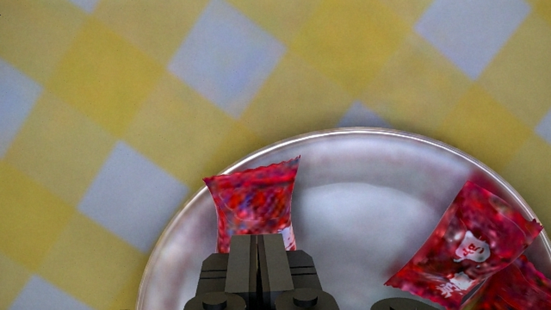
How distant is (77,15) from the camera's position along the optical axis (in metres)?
0.179

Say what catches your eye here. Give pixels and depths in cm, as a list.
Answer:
- red wrapped candy [440,263]: 18.7 cm

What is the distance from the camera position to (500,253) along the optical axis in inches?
7.15

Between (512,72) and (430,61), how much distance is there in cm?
2.7

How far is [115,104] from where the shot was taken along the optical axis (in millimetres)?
186

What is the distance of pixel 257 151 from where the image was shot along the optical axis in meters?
0.173

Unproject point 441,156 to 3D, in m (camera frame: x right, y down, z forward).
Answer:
(0.050, 0.000, 0.179)

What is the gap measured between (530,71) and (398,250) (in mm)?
72

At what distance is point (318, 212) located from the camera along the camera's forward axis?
19.4 cm

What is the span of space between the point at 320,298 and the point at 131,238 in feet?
0.319

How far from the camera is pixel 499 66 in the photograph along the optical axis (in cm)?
18.7

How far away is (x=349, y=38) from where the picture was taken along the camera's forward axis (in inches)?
7.21

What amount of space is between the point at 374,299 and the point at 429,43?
8.8cm

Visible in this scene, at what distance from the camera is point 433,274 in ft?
0.623

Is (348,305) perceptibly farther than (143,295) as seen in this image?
Yes

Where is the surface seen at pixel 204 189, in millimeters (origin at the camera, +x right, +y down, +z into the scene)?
(-21, 10, 175)

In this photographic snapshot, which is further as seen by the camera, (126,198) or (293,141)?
(126,198)
